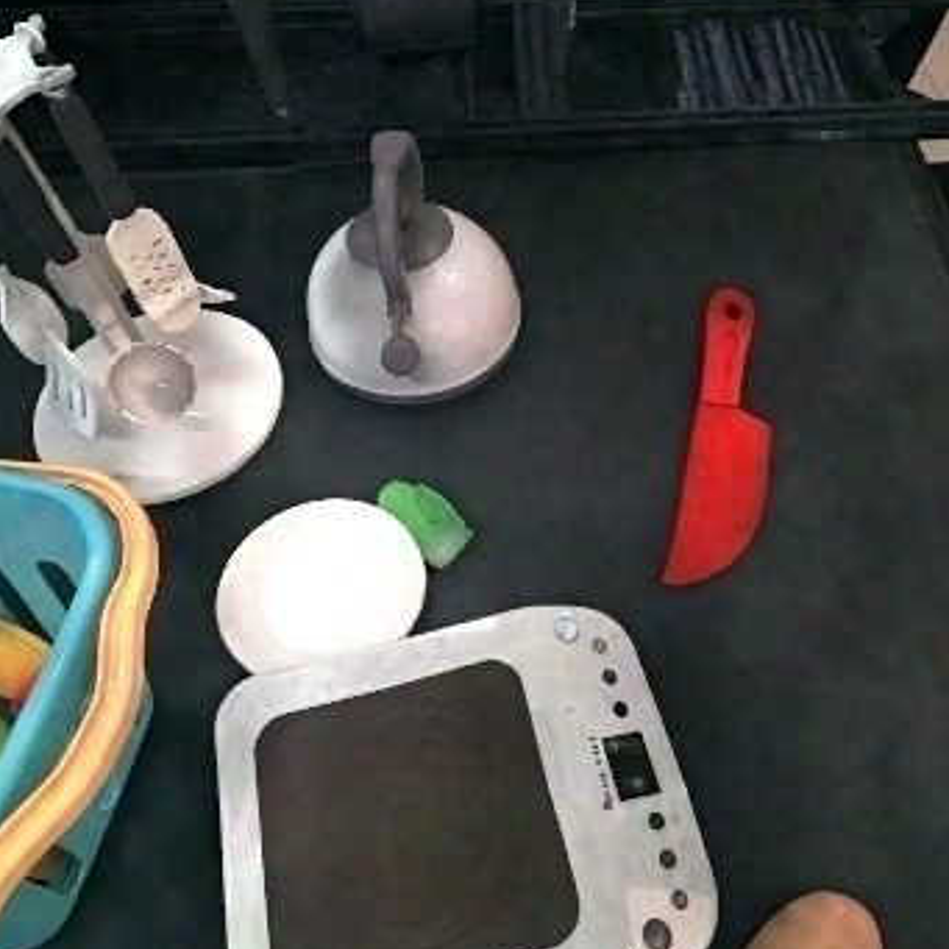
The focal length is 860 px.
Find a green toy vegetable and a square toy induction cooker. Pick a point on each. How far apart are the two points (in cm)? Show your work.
Green toy vegetable: at (449, 535), depth ≈ 43.8 cm
Square toy induction cooker: at (421, 794), depth ≈ 34.2 cm
Offset across the image ≈ 9.6 cm
Depth offset = 43.8 − 34.2 = 9.6 cm
Straight-line distance = √(offset across the image² + depth offset²) = √(9.6² + 9.6²) = 13.6 cm
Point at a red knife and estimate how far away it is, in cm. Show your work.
Pixel: (711, 530)
Edges: (693, 436), (767, 448)
Apparent span = √((767 − 693)² + (448 − 436)²) = 75 px
Real span ≈ 4.1 cm
Distance from the camera = focal length × real span ÷ apparent span = 860 × 4.1 ÷ 75 = 47.0 cm
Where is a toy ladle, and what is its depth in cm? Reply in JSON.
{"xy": [137, 368], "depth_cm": 42.8}
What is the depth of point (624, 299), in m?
0.536
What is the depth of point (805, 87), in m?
0.658
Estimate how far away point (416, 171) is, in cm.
48.1
